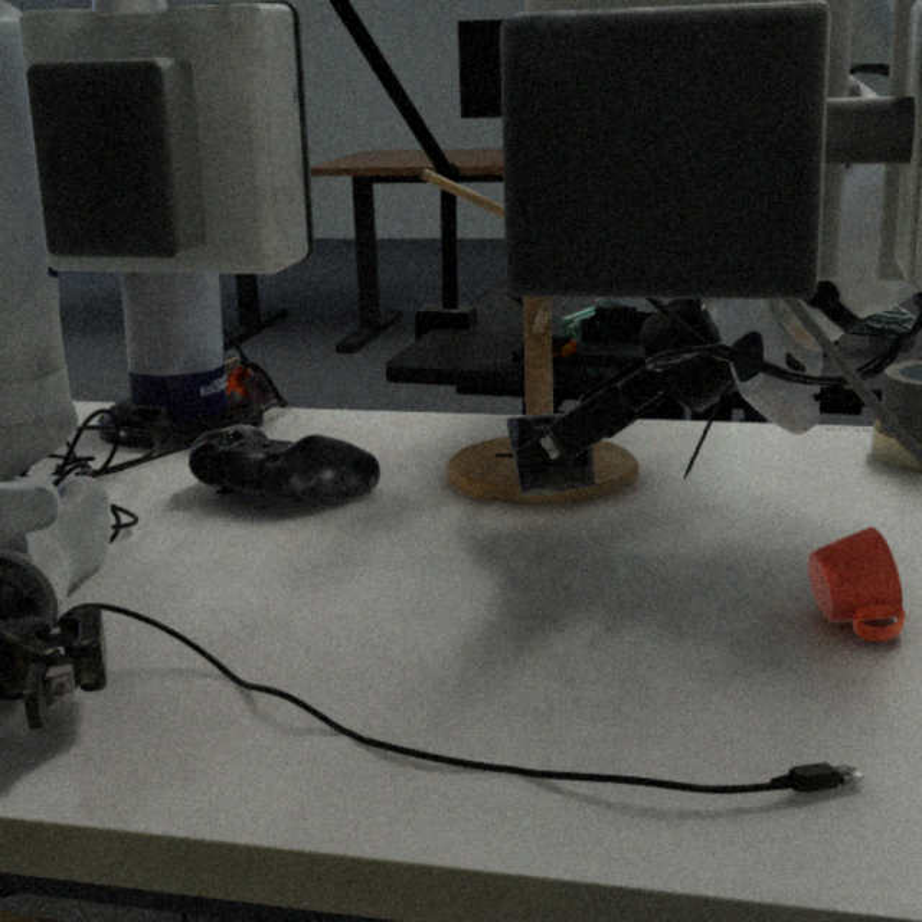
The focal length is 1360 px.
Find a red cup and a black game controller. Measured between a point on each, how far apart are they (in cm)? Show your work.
Red cup: pixel (872, 585), depth ≈ 82.7 cm
Black game controller: pixel (225, 451), depth ≈ 110.0 cm
Gap across the image ≈ 45.0 cm
Depth gap = 110.0 − 82.7 = 27.3 cm
Distance = √(gap across the image² + depth gap²) = √(45.0² + 27.3²) = 52.6 cm
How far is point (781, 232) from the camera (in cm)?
45.8
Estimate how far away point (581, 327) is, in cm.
159.5
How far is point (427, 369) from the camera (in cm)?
151.4
